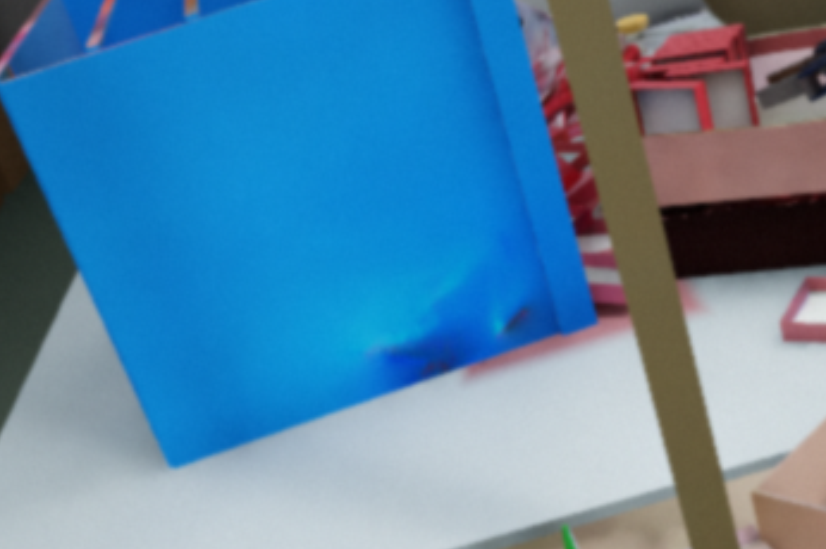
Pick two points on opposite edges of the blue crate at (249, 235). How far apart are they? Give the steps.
True size ≈ 46.8 cm
Edges: (67, 245), (536, 85)
Size in pixels = √((536 - 67)² + (245 - 85)²) = 496 px
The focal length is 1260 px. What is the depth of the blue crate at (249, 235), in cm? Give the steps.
Depth = focal length × true size / size in pixels = 1260 × 46.8 / 496 = 118.9 cm
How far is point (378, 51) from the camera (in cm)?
117.0
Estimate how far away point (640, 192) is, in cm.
74.5
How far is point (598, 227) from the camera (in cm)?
151.4
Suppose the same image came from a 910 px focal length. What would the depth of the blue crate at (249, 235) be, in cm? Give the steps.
Depth = focal length × true size / size in pixels = 910 × 46.8 / 496 = 85.9 cm
